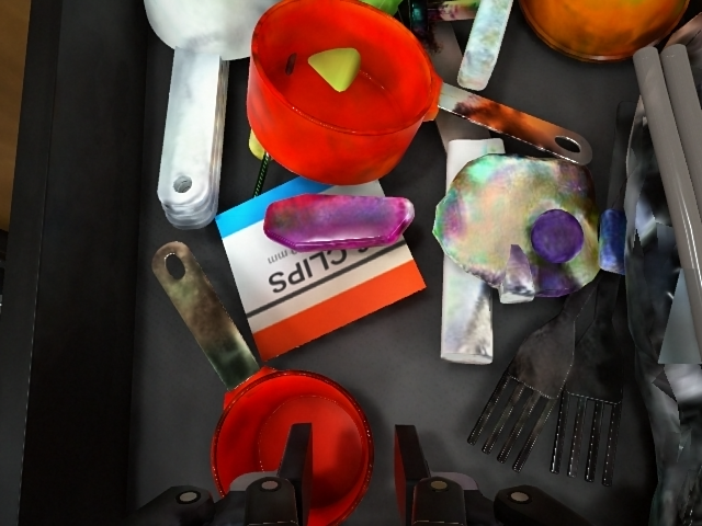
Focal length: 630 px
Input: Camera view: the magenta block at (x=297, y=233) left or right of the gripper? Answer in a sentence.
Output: Relative to my fingers, the magenta block at (x=297, y=233) is on my left.
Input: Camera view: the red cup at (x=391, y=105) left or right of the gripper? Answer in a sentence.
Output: Relative to my fingers, the red cup at (x=391, y=105) is on my right.
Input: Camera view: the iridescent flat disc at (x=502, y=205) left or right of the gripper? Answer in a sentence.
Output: Relative to my fingers, the iridescent flat disc at (x=502, y=205) is on my right.
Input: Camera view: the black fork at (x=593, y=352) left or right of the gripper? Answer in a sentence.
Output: Relative to my fingers, the black fork at (x=593, y=352) is on my right.
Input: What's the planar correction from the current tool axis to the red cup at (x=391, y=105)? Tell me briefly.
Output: Go 0.7 inches right and 4.6 inches up.
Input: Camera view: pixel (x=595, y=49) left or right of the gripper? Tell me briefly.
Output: Relative to my fingers, pixel (x=595, y=49) is on my right.
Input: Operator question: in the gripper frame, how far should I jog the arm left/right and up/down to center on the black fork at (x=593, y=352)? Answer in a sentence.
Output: It's 3.7 inches right and 0.7 inches up in the gripper's frame.
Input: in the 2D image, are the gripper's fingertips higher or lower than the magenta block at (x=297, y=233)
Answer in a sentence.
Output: In the 2D image, the gripper's fingertips appear lower than the magenta block at (x=297, y=233).
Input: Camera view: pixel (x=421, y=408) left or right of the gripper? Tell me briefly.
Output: Relative to my fingers, pixel (x=421, y=408) is on my right.
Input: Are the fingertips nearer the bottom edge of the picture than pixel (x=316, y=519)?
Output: No.
